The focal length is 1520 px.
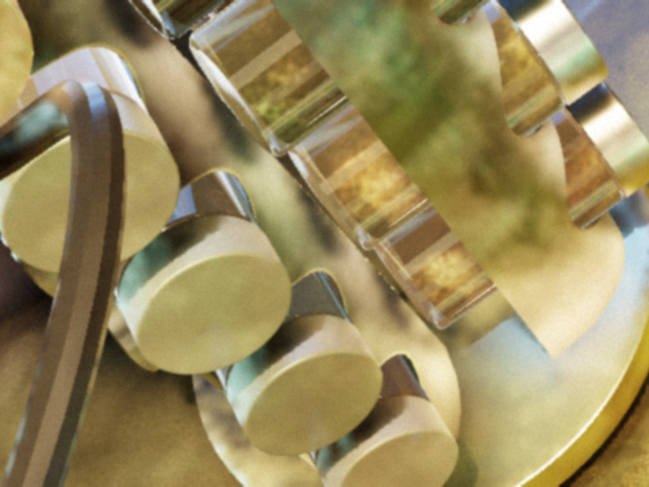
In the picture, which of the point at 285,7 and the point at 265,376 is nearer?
the point at 285,7

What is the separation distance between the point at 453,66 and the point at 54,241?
0.418 feet

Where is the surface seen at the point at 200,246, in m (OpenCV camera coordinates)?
(-0.031, 0.001, 0.379)

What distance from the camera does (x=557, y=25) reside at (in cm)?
44.1

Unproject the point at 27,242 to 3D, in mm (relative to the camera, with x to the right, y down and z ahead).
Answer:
(-68, 0, 349)

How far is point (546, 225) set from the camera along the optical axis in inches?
18.81

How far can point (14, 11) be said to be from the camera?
0.307 metres

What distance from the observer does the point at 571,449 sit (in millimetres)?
505

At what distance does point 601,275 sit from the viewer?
20.17 inches

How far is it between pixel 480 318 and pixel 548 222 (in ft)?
0.235

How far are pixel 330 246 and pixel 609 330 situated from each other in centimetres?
11.6

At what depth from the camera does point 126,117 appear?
1.130 feet

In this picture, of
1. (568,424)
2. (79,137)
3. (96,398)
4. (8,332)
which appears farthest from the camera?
(8,332)

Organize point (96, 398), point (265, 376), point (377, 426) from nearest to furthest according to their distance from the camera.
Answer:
point (265, 376) < point (377, 426) < point (96, 398)

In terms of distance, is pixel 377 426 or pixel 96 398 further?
pixel 96 398

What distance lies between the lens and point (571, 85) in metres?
0.449

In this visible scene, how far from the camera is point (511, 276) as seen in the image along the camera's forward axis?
48.0 cm

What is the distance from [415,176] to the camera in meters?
0.431

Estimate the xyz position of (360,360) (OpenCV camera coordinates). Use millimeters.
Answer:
(10, 33, 428)

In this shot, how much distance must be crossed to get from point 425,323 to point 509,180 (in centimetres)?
10.7

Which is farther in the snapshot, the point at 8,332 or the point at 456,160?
the point at 8,332

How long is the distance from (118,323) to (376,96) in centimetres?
17.5

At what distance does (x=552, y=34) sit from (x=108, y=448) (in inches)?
11.07
